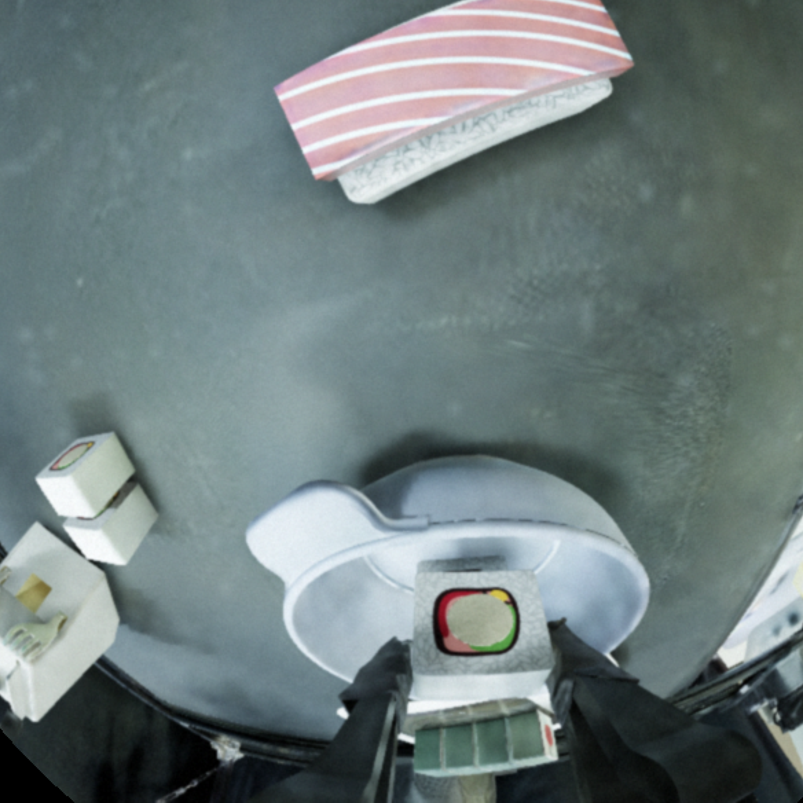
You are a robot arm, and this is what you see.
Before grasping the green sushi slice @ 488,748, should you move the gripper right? yep
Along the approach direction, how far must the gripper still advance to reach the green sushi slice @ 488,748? 4.4 cm
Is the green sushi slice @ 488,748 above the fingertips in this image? nope
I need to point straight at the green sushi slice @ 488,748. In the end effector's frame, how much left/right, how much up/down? 2.2 cm to the right, 16.9 cm down
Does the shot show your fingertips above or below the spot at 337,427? below
